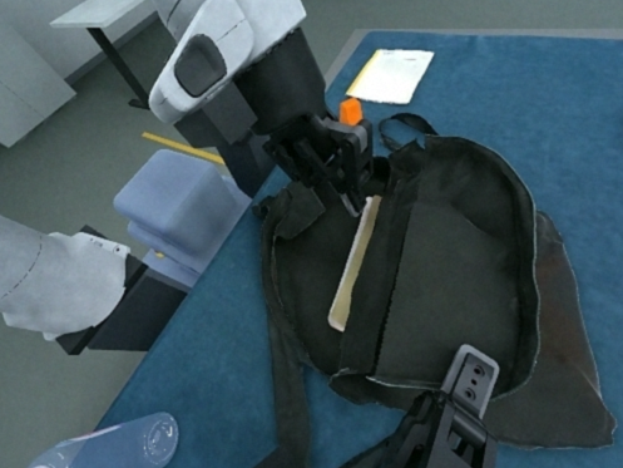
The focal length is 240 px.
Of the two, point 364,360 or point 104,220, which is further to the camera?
point 104,220

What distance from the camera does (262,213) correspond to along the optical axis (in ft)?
1.42

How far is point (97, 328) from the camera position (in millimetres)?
365

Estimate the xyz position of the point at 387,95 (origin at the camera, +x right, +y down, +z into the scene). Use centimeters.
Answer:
(16.8, -32.2, 55.5)

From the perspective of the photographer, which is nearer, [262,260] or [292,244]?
[262,260]

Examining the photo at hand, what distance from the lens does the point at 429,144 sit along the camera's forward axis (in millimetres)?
309

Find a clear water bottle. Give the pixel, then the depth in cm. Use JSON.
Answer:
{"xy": [146, 443], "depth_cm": 24.7}

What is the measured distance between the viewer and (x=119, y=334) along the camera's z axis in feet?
1.32

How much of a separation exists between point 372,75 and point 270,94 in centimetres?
55.5

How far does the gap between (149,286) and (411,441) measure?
45.8 centimetres

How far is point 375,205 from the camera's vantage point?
39.5 centimetres

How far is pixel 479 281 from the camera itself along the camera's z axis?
0.739ft

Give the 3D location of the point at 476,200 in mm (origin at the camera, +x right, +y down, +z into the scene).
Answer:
(161, -36, 263)

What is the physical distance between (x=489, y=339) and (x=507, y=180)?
0.15m

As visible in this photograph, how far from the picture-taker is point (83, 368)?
106.0 centimetres

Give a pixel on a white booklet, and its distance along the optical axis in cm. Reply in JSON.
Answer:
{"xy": [385, 70], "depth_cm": 59.7}

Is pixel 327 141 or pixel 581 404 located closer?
pixel 327 141

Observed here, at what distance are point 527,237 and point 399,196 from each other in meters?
0.13

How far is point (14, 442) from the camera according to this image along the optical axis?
37.11 inches
